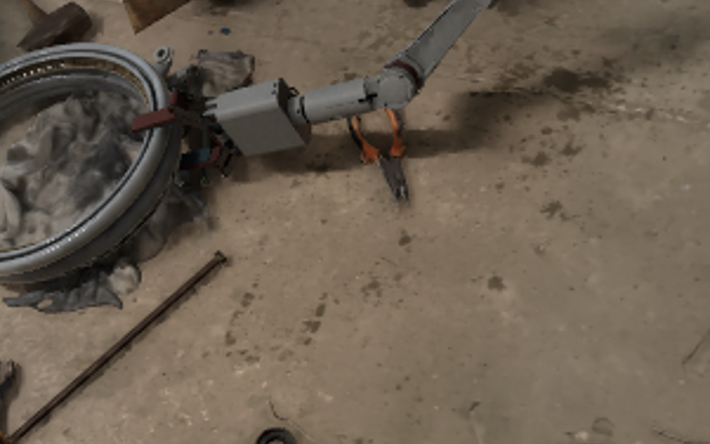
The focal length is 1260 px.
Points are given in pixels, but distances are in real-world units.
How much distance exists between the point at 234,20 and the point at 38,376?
560 mm

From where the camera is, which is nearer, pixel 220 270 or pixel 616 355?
pixel 616 355

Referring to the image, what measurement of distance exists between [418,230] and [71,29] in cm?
57.6

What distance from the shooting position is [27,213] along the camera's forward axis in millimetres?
1602

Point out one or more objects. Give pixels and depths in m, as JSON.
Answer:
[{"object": "large grey ring", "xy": [90, 239], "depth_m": 1.484}, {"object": "metal scraper", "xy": [145, 8], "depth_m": 1.717}, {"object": "sledgehammer", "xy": [38, 36], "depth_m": 1.739}]

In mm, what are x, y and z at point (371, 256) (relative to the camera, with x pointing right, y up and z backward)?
(20, -41, -1506)

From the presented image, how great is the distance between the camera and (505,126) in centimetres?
157.9

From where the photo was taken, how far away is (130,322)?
59.50 inches

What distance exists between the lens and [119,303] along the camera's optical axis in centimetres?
152.3

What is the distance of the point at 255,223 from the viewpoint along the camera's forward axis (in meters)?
1.561

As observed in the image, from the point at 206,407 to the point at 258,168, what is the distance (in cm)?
32.8

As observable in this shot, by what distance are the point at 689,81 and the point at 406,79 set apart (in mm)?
388

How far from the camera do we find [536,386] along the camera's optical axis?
137.6cm

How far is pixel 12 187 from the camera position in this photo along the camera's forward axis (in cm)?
161.1

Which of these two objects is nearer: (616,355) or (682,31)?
(616,355)

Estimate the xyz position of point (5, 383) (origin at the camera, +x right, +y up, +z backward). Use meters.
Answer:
(-0.396, -0.185, -1.481)

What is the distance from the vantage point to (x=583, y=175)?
1.519 meters
